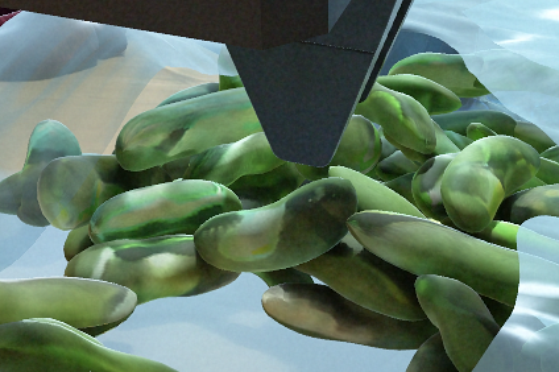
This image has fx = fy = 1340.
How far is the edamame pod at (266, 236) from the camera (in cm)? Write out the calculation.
Real size: about 3.6 cm
Endpoints: (203, 259), (357, 205)
Apparent size = sqrt((357 - 203)^2 + (259 - 205)^2) = 163 px
Depth = focal length * real size / apparent size = 1340 * 3.6 / 163 = 29.6 cm
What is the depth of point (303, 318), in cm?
28.0
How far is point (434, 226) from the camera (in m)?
0.274
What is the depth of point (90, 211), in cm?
28.0
